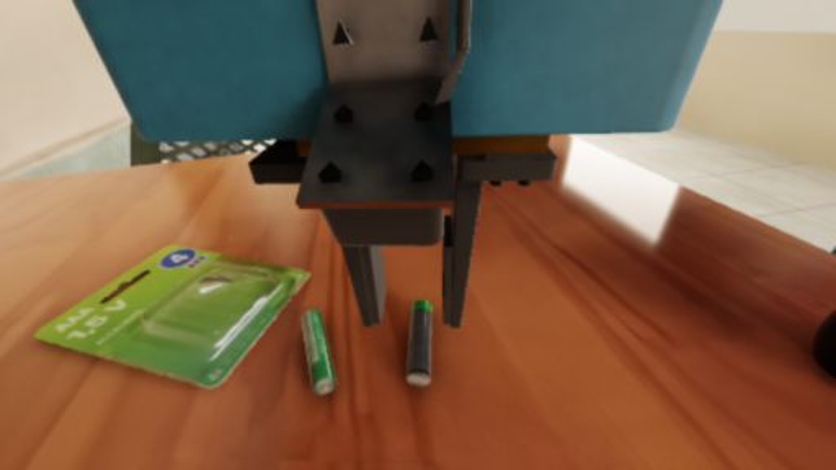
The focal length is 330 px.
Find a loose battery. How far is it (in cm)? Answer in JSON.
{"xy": [415, 346], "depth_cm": 14.8}
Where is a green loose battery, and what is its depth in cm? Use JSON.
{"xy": [320, 385], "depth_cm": 13.8}
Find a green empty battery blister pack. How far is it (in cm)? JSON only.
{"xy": [208, 310], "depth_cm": 17.0}
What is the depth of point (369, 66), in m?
0.072
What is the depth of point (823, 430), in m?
0.122
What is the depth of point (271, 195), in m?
0.312
